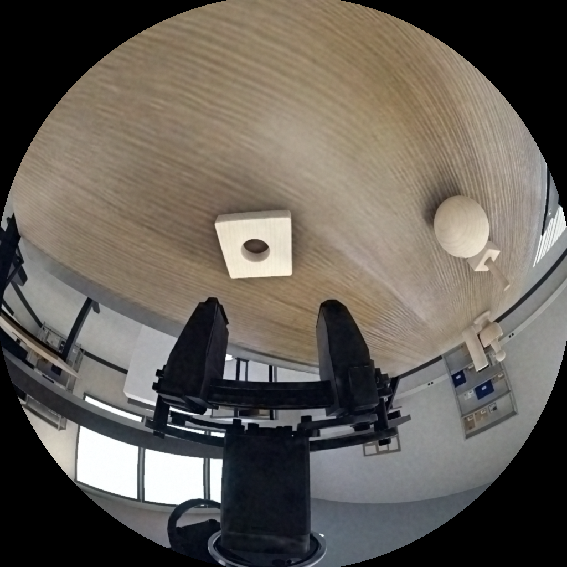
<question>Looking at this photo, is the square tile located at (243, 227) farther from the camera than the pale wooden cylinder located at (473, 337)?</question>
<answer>Nope</answer>
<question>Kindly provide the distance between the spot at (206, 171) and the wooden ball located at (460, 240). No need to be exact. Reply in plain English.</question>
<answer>About 15 centimetres.</answer>
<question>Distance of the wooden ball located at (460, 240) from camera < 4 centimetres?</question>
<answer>Nope</answer>
